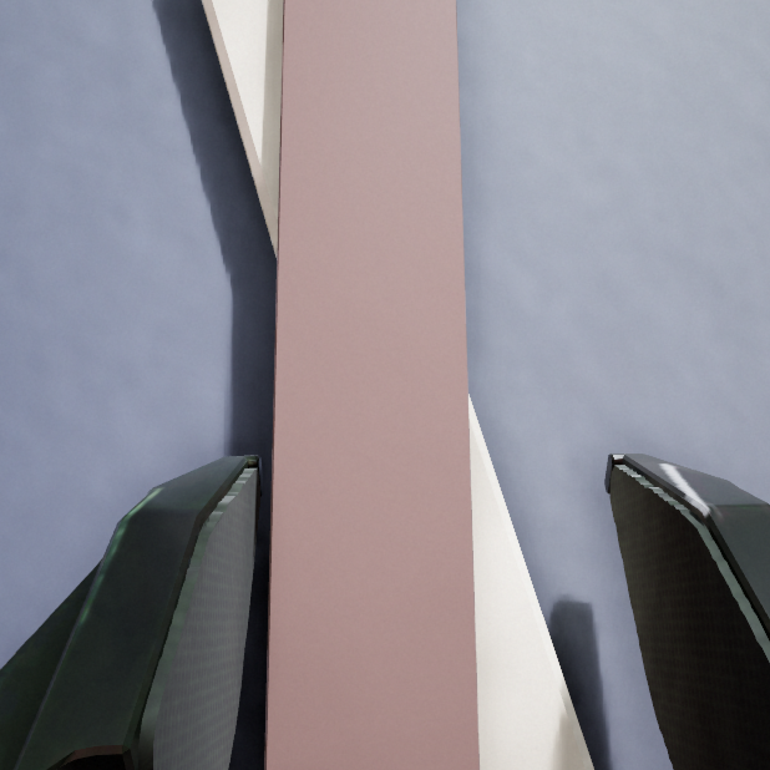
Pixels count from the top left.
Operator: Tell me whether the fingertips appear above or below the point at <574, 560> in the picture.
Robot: above
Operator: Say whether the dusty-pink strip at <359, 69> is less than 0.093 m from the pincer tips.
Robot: yes
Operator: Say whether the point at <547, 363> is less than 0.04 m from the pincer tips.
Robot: yes
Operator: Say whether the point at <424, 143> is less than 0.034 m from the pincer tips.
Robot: no
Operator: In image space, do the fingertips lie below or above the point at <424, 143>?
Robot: below
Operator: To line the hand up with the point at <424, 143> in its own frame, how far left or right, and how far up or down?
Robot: 0.001 m to the left, then 0.038 m up
